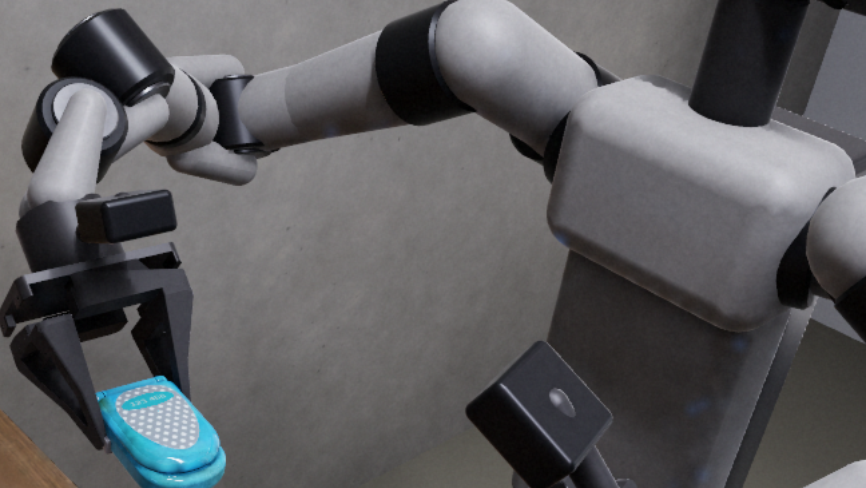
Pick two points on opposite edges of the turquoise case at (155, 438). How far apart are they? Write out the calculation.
Physical span ≈ 5.5 cm
Opposite edges: (125, 469), (191, 403)
Span in the image = √((191 − 125)² + (469 − 403)²) = 93 px
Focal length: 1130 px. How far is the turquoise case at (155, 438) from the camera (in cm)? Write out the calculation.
Distance = focal length × physical span / span in the image = 1130 × 5.5 / 93 = 66.8 cm
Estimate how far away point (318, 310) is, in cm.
200.8
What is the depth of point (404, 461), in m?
2.46
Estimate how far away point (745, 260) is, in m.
0.78
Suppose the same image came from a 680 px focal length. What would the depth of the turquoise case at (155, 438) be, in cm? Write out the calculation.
Distance = focal length × physical span / span in the image = 680 × 5.5 / 93 = 40.2 cm
